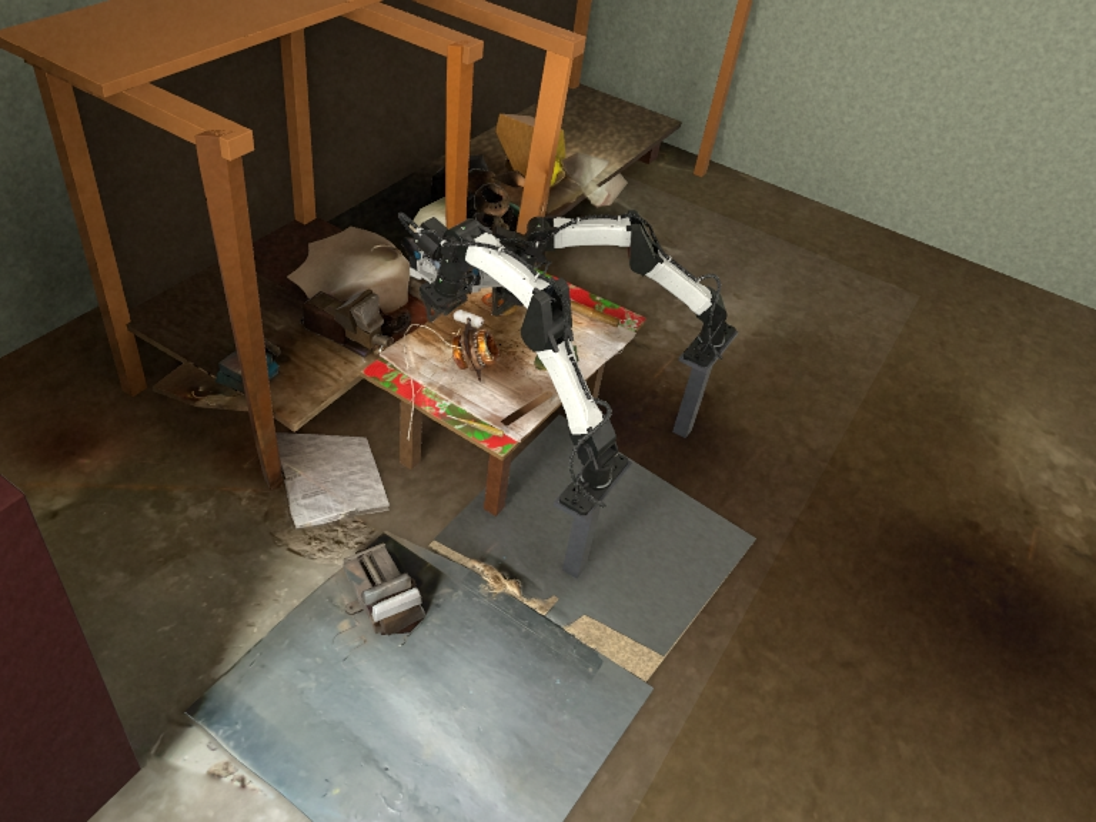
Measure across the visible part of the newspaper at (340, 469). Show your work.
Real span ≈ 22.9 cm
Edges: (285, 481), (375, 463)
Apparent span = √((375 − 285)² + (481 − 463)²) = 92 px
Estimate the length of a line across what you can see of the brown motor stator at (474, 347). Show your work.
Real span ≈ 11.5 cm
Edges: (460, 369), (487, 329)
Apparent span = √((487 − 460)² + (369 − 329)²) = 48 px
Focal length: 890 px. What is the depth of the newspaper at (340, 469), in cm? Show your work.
Distance = focal length × real span ÷ apparent span = 890 × 22.9 ÷ 92 = 221.5 cm
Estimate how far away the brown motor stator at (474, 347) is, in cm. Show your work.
Distance = focal length × real span ÷ apparent span = 890 × 11.5 ÷ 48 = 213.2 cm
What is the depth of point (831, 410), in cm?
272.2
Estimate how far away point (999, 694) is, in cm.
205.4
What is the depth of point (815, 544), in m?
2.318
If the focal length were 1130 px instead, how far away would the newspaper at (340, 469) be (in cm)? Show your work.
Distance = focal length × real span ÷ apparent span = 1130 × 22.9 ÷ 92 = 281.3 cm
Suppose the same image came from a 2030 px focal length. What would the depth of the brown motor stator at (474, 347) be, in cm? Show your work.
Distance = focal length × real span ÷ apparent span = 2030 × 11.5 ÷ 48 = 486.4 cm
